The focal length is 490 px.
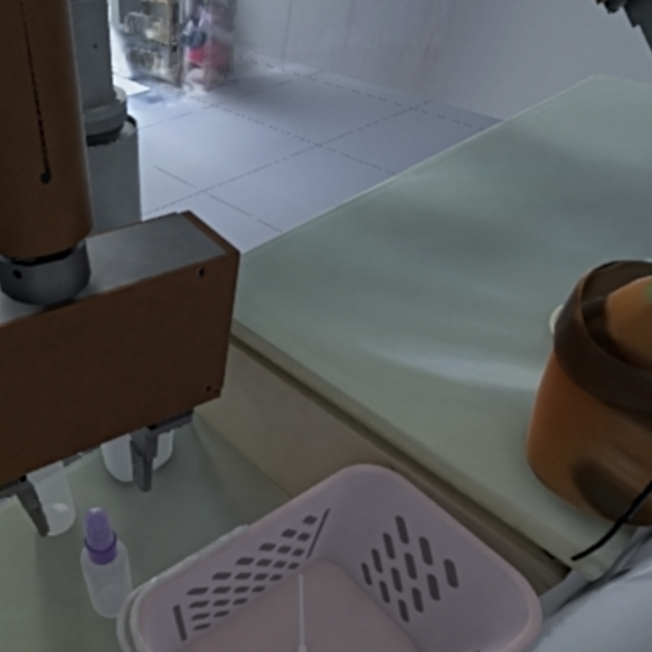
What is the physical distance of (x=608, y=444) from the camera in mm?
340

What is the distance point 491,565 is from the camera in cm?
36.5

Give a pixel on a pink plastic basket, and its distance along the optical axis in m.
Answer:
[220,638], 0.360 m

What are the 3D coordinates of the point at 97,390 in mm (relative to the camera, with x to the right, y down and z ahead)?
(-101, 28, 197)

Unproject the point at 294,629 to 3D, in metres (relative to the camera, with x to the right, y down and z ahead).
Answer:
(-0.024, 0.265, 0.388)

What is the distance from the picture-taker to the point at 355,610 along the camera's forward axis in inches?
16.57

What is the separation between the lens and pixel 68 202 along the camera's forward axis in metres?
0.15

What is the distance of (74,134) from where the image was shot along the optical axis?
0.15 m

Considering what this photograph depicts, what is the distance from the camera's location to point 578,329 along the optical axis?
1.097 feet

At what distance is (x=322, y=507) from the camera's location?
393 mm

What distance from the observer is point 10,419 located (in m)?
0.17
